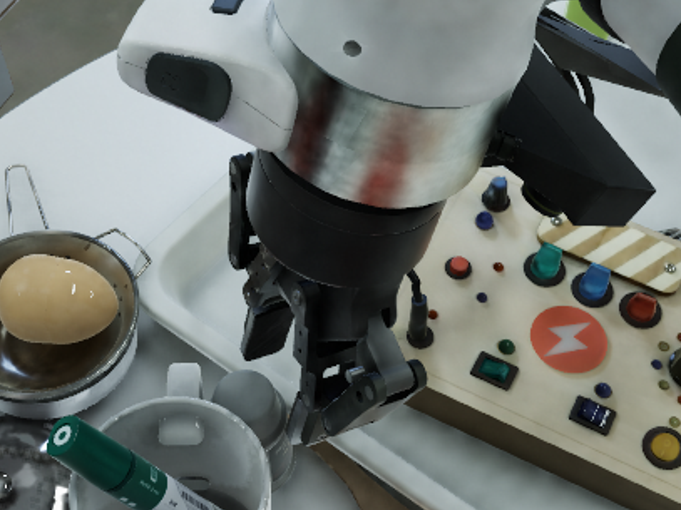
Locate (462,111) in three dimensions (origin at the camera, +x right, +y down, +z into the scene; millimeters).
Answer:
(38, -45, 342)

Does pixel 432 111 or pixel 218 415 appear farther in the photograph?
pixel 218 415

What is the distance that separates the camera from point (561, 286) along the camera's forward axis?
23.32 inches

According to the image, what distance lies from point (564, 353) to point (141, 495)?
23.2cm

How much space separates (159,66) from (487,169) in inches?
12.09

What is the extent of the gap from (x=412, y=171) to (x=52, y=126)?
396 mm

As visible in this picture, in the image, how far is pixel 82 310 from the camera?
56.3 centimetres

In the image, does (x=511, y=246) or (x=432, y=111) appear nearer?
(x=432, y=111)

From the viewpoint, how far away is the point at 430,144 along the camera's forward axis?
349mm

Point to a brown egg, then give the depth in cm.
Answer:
(47, 315), 56.1 cm

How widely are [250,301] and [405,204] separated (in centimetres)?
15.5

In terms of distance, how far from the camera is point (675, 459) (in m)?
0.536

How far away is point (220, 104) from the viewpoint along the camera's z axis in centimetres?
36.6

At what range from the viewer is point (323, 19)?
13.00 inches

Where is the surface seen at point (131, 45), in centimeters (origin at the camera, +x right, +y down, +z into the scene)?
(-6.9, -6.9, 36.5)

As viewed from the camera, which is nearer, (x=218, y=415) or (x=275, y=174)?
(x=275, y=174)

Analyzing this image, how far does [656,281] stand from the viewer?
0.591 m

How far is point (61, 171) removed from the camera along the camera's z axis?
67.3cm
